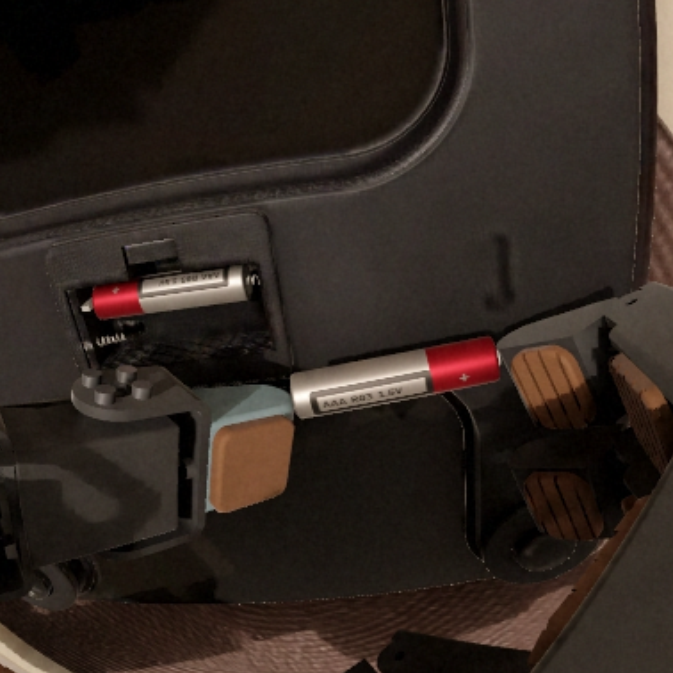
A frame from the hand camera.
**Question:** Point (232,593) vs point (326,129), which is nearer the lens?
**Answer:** point (326,129)

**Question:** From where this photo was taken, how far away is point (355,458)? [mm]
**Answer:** 169 mm

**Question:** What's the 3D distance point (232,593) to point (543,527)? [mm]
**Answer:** 146 mm

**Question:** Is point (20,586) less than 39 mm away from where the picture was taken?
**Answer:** nope

